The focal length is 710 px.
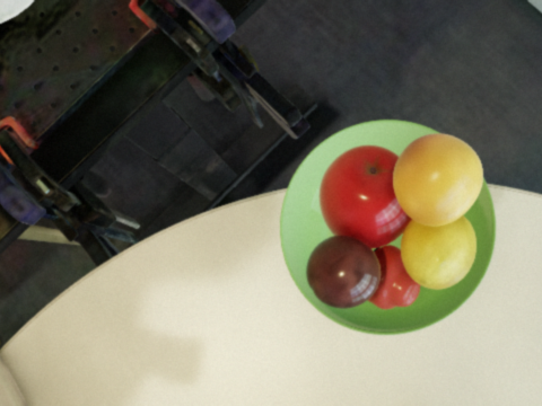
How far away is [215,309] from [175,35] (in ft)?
0.807

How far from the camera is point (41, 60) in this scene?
26.77 inches

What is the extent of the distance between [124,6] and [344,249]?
0.342 meters

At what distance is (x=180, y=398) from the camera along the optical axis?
58.8cm

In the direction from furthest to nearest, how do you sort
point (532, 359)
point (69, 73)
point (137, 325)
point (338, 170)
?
point (69, 73) > point (137, 325) > point (532, 359) > point (338, 170)

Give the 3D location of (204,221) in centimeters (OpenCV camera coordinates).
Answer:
(-5.6, 1.6, 60.6)

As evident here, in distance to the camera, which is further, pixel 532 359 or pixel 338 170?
pixel 532 359

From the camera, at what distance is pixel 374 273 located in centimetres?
49.6

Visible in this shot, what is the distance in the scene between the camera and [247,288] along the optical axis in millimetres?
593

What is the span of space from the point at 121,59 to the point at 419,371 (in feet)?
1.280

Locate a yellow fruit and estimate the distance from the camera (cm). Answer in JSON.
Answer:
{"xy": [454, 258], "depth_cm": 48.9}

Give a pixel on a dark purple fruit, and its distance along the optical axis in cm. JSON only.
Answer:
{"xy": [348, 267], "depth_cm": 49.0}

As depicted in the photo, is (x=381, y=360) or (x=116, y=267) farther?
(x=116, y=267)

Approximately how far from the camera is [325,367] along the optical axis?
57.4 centimetres

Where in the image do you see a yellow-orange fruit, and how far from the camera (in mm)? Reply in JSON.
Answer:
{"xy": [425, 167], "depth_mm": 460}

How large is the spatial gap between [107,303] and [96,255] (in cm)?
10.7

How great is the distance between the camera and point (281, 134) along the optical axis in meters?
1.601

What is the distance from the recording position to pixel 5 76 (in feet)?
2.240

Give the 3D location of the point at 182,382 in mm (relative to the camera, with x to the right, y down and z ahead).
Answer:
(-73, 149, 589)

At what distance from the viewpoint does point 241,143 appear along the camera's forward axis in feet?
5.285
